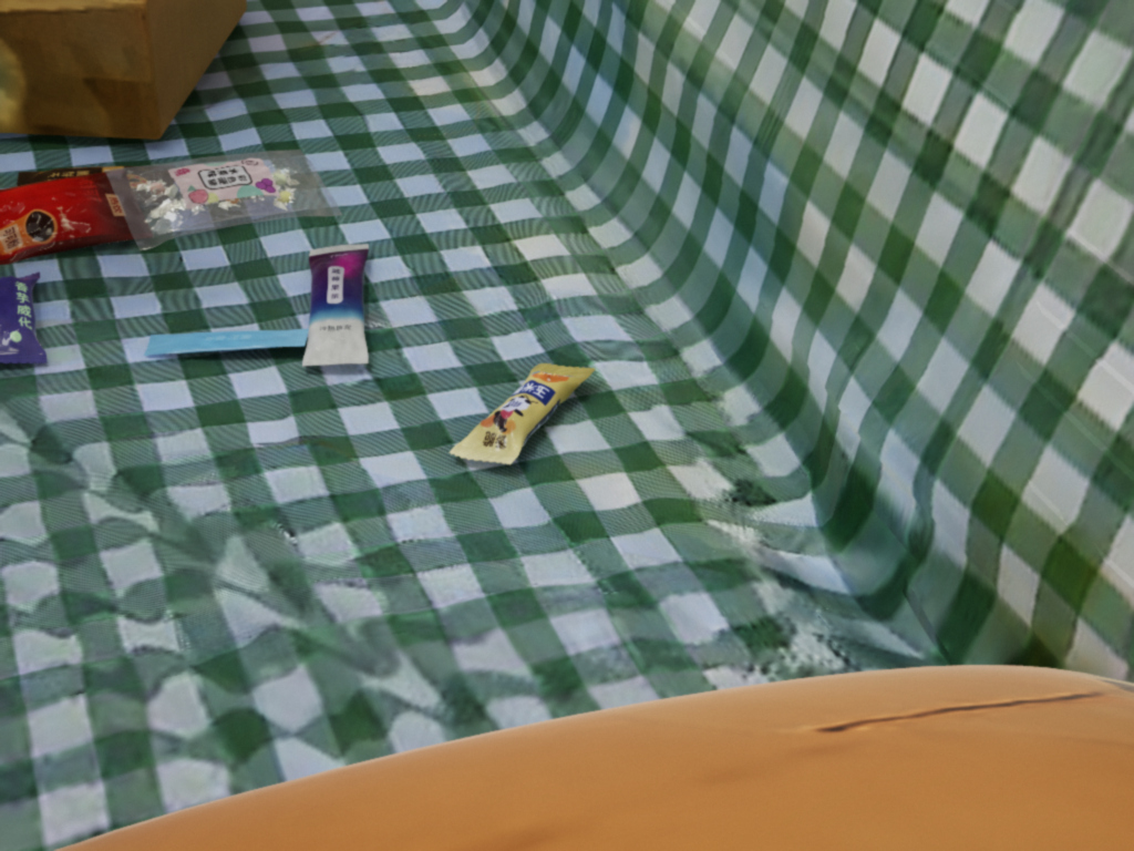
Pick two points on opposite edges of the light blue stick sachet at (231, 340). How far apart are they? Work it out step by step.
Real size ~ 9.9 cm
Opposite edges: (148, 345), (306, 337)
Size in pixels = sqrt((306 - 148)**2 + (345 - 337)**2) = 158 px
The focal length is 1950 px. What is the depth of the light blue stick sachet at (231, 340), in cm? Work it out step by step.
Distance from the camera = focal length * real size / size in pixels = 1950 * 9.9 / 158 = 122.2 cm
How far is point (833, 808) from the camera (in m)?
0.595
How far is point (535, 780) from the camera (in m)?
0.653
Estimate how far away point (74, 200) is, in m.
1.333
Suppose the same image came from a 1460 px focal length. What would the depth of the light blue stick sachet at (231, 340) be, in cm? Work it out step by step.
Distance from the camera = focal length * real size / size in pixels = 1460 * 9.9 / 158 = 91.5 cm
